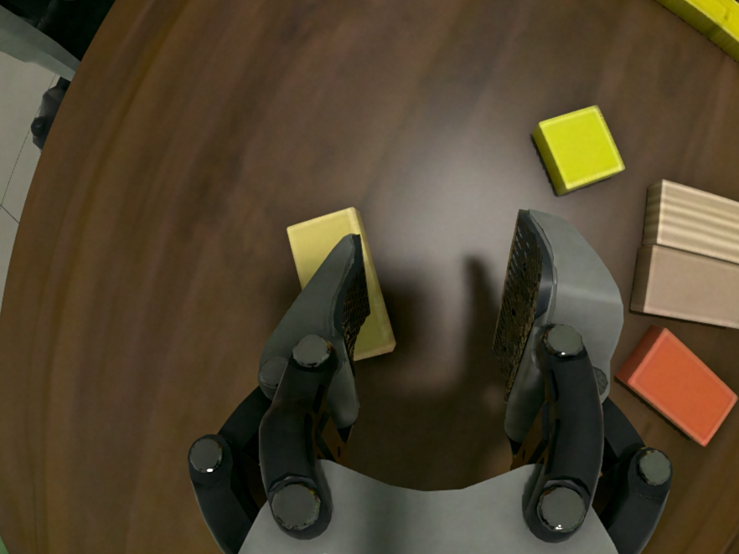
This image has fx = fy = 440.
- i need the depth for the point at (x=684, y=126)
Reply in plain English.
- Somewhere near 164 millimetres.
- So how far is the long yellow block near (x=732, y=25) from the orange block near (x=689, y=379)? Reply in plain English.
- My estimate is 187 millimetres.
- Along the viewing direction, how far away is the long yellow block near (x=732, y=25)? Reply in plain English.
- Somewhere near 143 millimetres.
